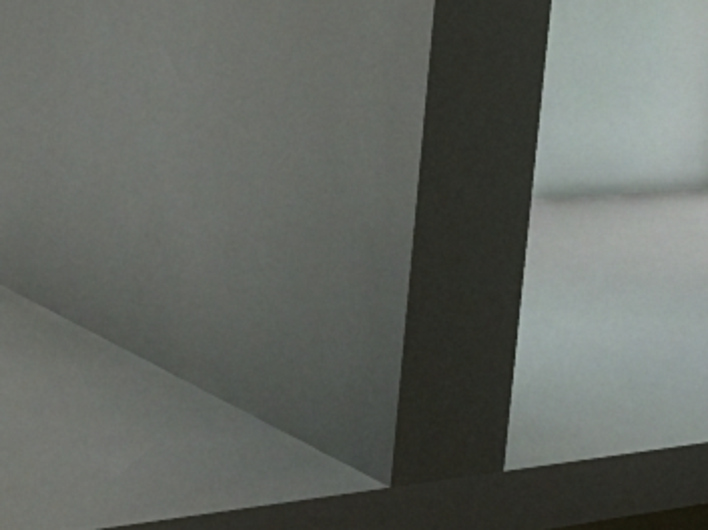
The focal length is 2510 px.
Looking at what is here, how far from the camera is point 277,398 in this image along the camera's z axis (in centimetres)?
66.5

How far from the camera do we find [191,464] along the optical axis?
2.069 feet

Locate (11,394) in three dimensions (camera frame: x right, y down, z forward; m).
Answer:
(-0.092, 0.035, 0.678)

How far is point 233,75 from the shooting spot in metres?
0.673

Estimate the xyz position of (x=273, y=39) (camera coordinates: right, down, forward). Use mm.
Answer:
(-21, -59, 656)

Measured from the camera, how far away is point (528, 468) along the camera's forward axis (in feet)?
2.134

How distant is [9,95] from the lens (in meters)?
0.781

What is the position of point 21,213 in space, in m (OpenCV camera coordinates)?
(-0.102, -0.016, 0.779)

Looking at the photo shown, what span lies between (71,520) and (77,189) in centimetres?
18.6

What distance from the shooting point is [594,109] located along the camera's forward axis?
39.74 inches

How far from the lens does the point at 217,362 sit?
0.689 metres

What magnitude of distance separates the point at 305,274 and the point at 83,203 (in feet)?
0.389

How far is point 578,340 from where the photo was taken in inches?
30.89

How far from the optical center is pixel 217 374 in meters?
0.690
